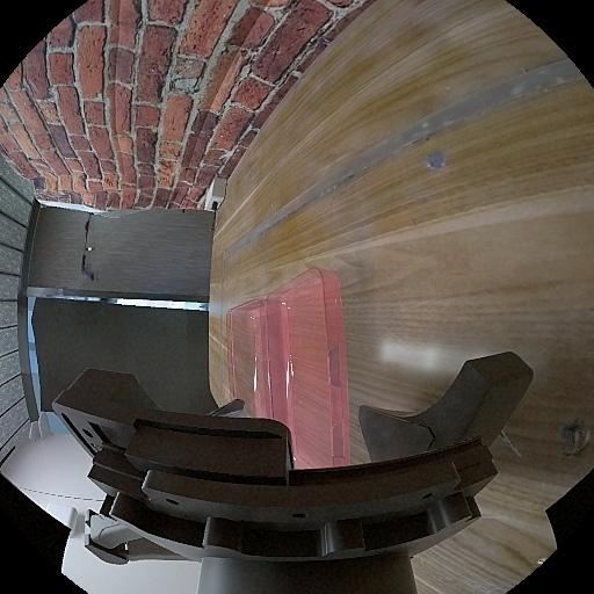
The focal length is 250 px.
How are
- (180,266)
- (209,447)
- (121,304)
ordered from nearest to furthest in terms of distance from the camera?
(209,447)
(121,304)
(180,266)

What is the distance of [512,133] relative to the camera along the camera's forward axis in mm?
83

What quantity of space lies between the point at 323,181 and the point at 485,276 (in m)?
0.200

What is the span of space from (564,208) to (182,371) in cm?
213.7

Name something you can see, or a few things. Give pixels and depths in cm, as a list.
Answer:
- white power outlet box [219,197]: 72.3 cm

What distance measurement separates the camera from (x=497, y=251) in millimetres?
104

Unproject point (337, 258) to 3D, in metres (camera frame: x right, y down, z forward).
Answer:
(0.038, -0.037, 0.232)

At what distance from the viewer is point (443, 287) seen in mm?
136

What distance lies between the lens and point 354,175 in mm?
210

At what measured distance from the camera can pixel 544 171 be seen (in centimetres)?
7.1

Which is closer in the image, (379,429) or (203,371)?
(379,429)

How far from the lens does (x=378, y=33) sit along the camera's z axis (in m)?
0.156

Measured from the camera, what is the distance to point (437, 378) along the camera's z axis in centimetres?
13.4

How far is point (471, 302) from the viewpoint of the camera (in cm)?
11.8

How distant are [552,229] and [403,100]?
157 mm

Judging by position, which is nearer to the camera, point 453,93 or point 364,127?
point 453,93

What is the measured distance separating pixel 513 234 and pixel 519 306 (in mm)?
38

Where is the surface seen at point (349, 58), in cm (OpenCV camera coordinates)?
(6.5, -29.4, 20.3)
